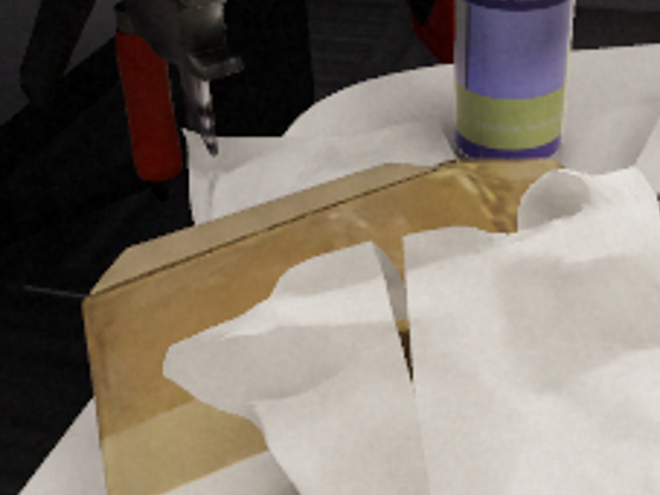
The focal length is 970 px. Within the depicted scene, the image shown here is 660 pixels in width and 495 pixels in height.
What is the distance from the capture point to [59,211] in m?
1.605

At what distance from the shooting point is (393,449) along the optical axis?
0.165 metres

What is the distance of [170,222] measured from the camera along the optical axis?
169.3 cm

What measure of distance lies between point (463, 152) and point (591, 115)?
76mm

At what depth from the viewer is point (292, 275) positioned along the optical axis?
0.157 m

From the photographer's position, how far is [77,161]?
1.880 m

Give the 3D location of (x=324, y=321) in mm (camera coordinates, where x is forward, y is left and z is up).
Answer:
(158, 1, -12)

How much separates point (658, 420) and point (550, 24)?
0.873ft

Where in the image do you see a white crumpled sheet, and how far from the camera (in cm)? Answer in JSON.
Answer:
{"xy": [521, 435], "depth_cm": 15.7}

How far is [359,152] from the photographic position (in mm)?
443

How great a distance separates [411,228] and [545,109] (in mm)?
152

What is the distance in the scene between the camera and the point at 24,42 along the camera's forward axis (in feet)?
6.029

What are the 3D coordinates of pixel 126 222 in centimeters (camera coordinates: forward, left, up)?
(170.2, 34.5, 4.4)

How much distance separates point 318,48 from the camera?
2.227 metres

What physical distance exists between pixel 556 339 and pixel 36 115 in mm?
1864
